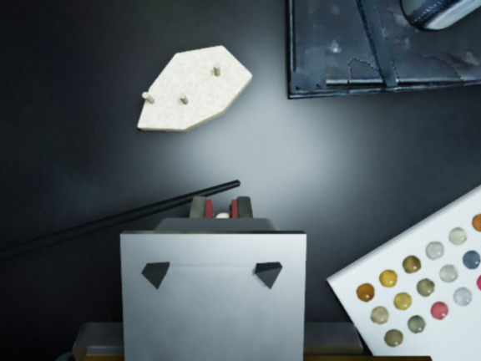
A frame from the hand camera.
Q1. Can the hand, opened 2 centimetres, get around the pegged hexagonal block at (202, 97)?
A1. no

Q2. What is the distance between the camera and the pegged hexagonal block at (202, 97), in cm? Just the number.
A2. 18.1

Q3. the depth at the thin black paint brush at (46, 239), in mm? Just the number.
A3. 188

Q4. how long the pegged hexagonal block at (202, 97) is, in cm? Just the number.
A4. 5.2

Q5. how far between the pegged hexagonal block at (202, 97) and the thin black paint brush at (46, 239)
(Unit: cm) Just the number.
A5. 10.9

